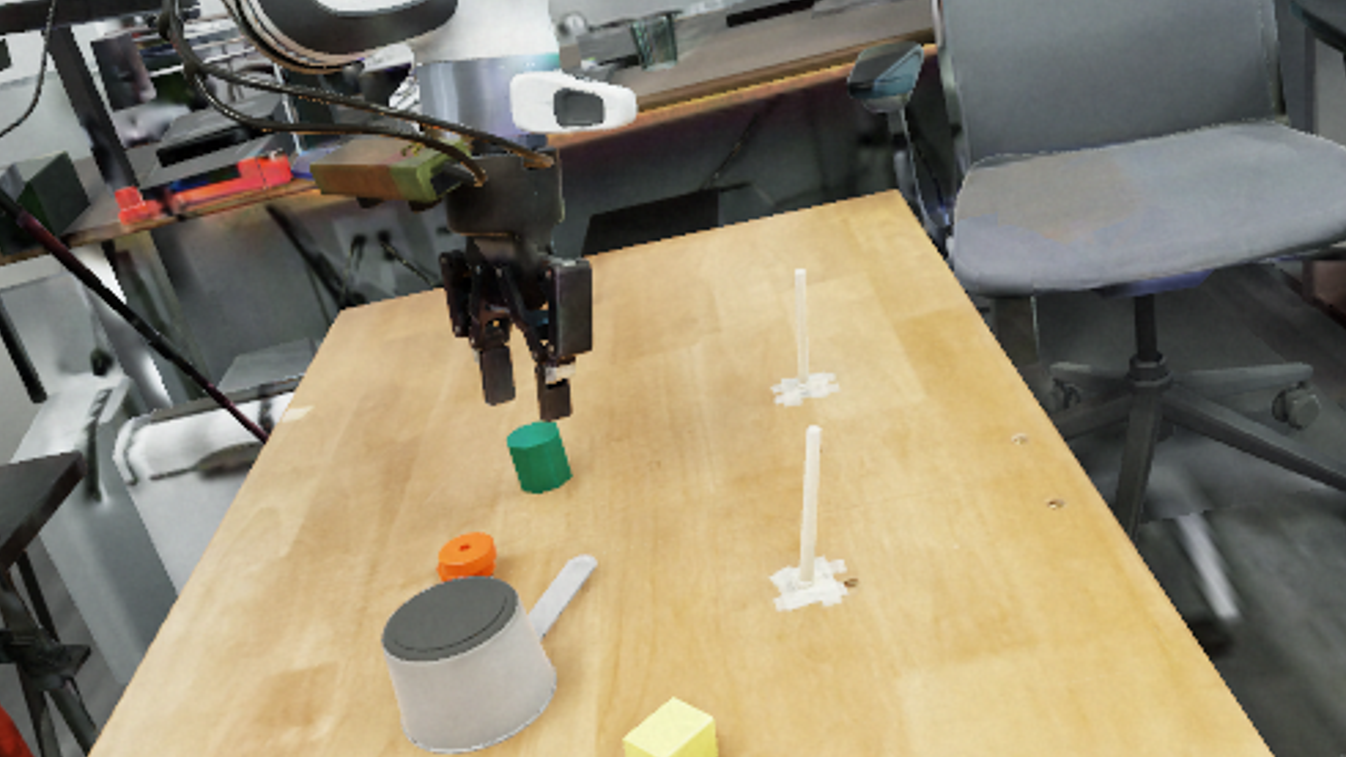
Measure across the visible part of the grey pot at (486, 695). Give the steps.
Actual size: about 8.5 cm
Opposite edges: (482, 576), (520, 730)
Size in the image = sqrt((520 - 482)^2 + (730 - 576)^2) = 159 px
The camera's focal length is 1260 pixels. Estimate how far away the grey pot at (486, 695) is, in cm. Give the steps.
Distance = focal length * actual size / size in the image = 1260 * 8.5 / 159 = 67.4 cm
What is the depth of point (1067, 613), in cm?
64.3
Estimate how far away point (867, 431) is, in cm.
85.8
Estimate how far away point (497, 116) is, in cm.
74.1
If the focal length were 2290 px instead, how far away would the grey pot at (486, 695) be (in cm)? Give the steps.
Distance = focal length * actual size / size in the image = 2290 * 8.5 / 159 = 122.4 cm
